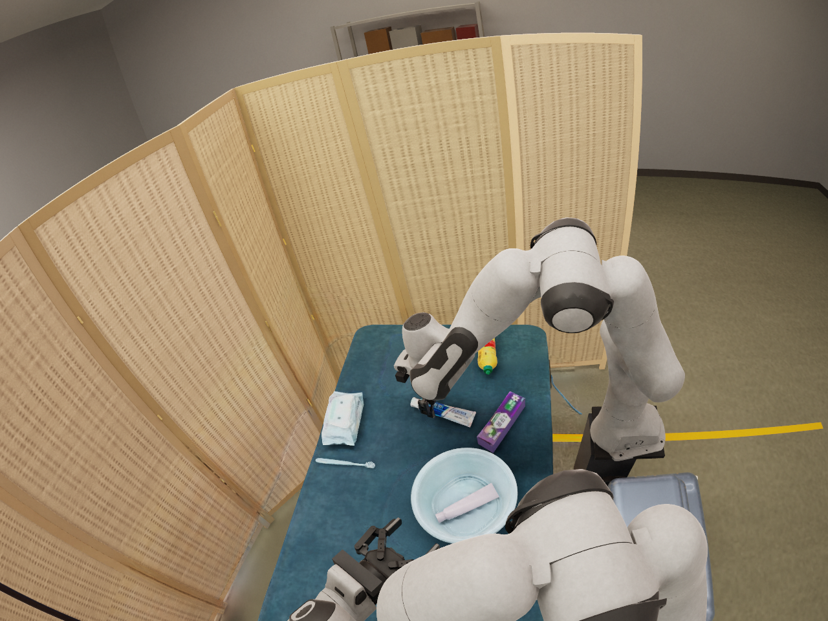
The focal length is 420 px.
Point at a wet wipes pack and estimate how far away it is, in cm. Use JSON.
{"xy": [352, 404], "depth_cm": 125.1}
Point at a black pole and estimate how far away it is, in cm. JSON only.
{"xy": [31, 601], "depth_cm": 56.6}
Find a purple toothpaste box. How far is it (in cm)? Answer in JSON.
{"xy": [510, 404], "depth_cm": 117.5}
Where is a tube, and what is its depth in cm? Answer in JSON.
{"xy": [460, 509], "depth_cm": 97.6}
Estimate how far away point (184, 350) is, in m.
1.232
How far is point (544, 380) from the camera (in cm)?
126.3
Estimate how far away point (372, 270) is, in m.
1.831
